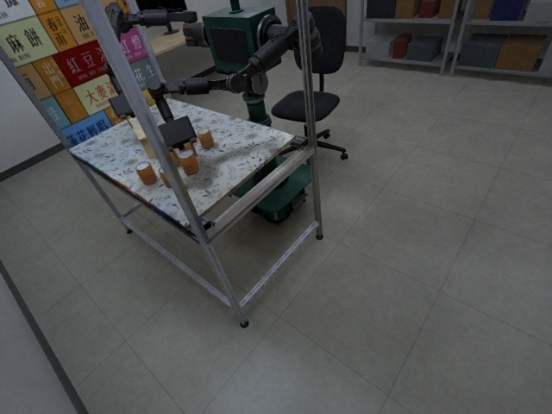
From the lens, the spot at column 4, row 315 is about 1.52 meters away.
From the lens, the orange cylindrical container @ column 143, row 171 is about 1.28 meters away.
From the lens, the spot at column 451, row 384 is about 1.27 meters away.
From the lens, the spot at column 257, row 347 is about 1.50 meters away.
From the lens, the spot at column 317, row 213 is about 1.77 meters away.
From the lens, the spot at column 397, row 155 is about 2.43 meters away.
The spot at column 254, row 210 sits 1.98 meters from the camera.
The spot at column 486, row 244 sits 1.72 meters from the camera.
